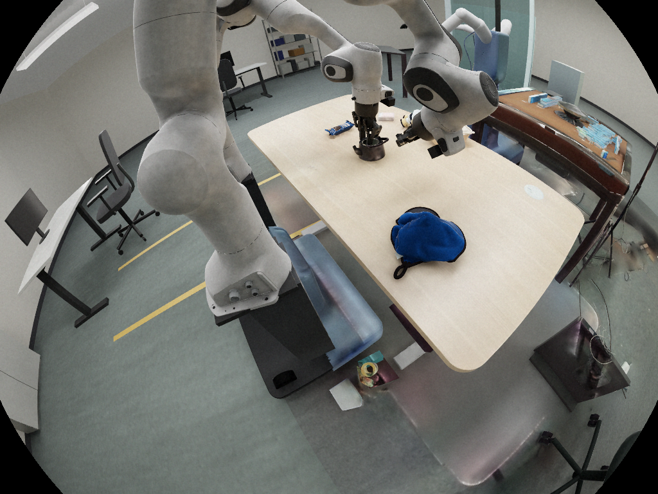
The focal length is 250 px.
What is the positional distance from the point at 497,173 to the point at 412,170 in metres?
0.296

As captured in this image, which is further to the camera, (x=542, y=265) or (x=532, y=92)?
(x=532, y=92)

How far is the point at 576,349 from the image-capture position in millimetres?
622

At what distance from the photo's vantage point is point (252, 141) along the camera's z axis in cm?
110.9

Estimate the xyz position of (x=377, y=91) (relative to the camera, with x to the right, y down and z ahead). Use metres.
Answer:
(0.138, -0.443, 0.607)

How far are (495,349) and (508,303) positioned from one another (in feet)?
0.353

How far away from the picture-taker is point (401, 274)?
500 mm

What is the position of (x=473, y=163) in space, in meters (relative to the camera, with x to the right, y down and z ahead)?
(0.486, -0.280, 0.714)

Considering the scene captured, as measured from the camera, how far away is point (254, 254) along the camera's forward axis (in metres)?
0.452

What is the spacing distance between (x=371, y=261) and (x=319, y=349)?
0.495 m

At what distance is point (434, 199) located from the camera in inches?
25.01

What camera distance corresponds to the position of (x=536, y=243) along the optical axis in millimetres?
481

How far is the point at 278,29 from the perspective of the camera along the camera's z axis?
0.523 m

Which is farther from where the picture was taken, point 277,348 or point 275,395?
point 277,348

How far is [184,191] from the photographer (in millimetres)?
242

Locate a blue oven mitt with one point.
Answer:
[425, 246]

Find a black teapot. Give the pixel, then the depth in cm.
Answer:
[364, 150], 77.7 cm

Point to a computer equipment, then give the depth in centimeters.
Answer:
[563, 372], 71.2 centimeters

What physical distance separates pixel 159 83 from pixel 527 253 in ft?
2.486

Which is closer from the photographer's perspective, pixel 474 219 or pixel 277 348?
pixel 474 219
